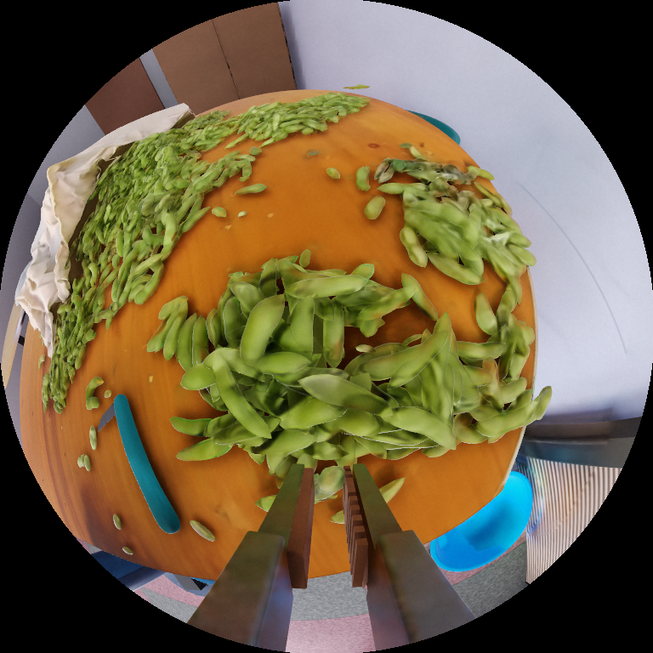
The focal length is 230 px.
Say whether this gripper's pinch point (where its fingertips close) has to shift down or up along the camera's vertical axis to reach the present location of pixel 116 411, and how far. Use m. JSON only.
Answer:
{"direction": "down", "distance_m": 0.018}

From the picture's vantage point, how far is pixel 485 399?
10.1 cm

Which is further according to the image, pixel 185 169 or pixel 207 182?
pixel 185 169

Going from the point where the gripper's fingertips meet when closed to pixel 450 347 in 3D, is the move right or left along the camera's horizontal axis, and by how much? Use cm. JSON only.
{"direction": "right", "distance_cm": 6.4}

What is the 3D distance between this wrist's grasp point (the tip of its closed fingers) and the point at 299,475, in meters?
0.013

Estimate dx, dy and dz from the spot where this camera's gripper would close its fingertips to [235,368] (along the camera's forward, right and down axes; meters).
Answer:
(0.036, -0.042, -0.032)

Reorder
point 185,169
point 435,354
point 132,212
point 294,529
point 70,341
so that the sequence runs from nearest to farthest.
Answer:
point 294,529
point 435,354
point 70,341
point 132,212
point 185,169

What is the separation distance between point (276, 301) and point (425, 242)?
11.4cm

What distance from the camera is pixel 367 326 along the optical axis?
0.124m

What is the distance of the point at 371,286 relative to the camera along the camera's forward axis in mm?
123

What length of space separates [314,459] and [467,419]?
85 millimetres

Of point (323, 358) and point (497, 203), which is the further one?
point (497, 203)

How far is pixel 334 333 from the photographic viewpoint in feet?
0.385

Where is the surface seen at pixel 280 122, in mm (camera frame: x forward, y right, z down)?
(232, -68, -299)

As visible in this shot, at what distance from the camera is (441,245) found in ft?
0.427

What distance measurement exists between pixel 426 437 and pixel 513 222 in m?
0.199

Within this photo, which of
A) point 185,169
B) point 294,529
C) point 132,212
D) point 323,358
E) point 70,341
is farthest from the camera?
point 185,169

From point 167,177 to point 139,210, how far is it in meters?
0.069

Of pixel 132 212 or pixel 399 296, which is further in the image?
pixel 132 212

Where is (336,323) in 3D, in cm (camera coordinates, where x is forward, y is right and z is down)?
(11.9, 0.5, -0.2)

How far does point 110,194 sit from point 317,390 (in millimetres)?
442

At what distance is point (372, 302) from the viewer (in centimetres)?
12.6

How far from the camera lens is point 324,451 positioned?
0.096 m

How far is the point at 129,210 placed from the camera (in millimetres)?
209

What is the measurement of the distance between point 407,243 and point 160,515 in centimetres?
26.1

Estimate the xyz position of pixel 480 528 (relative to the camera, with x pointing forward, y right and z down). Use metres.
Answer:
(0.526, 0.665, 0.870)

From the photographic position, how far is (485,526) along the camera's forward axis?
0.524m
